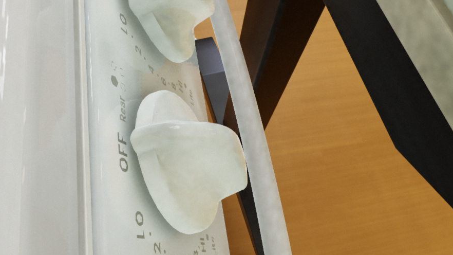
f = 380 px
### How wide should I open the fingers to get around the knob @ <182, 182> (cm)?
2.8 cm

